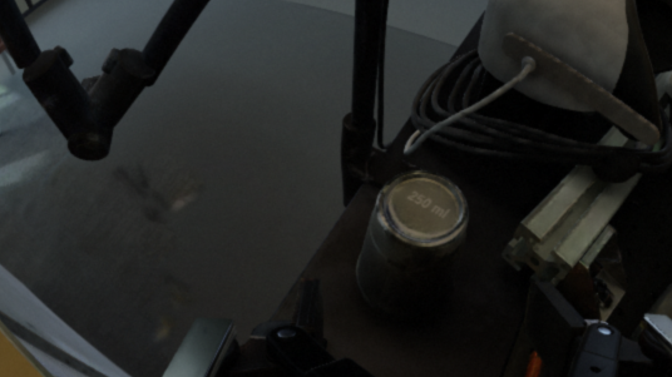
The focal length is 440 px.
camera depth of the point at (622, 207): 11.8 in
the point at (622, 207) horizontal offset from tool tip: 7.1 in to the right
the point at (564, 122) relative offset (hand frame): 6.5 in to the right, then 2.4 in up, then 8.9 in forward
